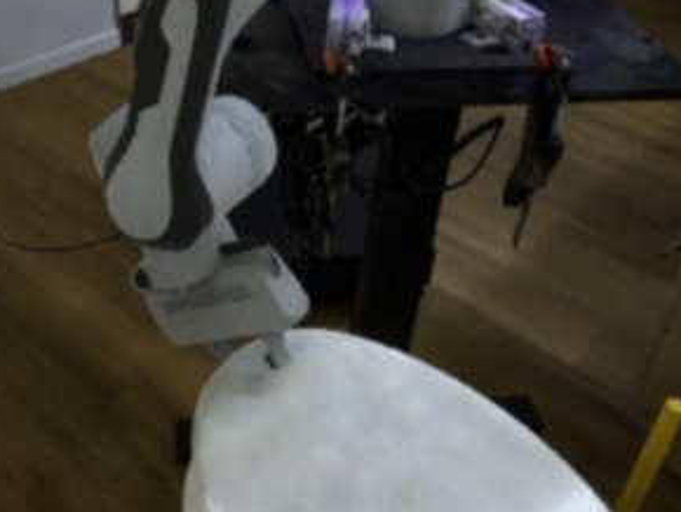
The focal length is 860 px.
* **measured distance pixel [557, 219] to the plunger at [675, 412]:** 1.18 m.
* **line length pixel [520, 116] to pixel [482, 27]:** 1.46 m.
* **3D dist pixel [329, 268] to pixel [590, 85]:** 0.75 m.
